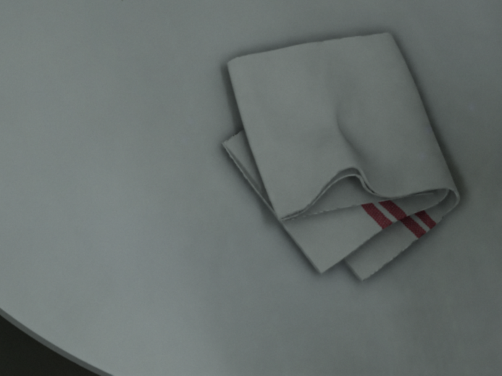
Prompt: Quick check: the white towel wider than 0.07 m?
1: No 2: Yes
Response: 2

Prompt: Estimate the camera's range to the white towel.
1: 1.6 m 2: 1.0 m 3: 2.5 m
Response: 1

